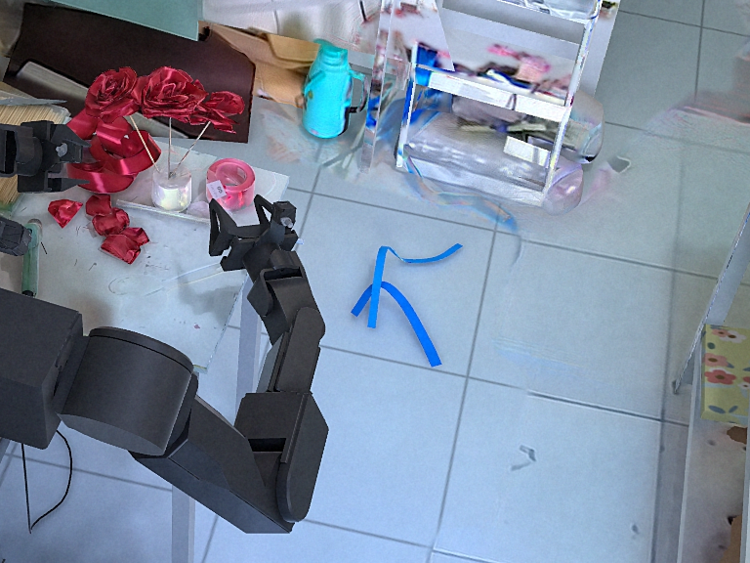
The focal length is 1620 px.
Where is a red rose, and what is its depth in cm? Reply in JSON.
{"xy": [229, 103], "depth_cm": 235.1}
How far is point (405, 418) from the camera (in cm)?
316.0
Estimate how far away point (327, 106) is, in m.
3.545
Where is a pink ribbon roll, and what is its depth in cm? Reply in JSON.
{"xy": [235, 198], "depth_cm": 248.5}
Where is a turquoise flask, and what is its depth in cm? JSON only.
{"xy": [329, 108], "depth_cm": 355.2}
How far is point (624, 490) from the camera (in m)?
3.098
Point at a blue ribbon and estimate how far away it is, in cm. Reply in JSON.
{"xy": [405, 305], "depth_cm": 327.8}
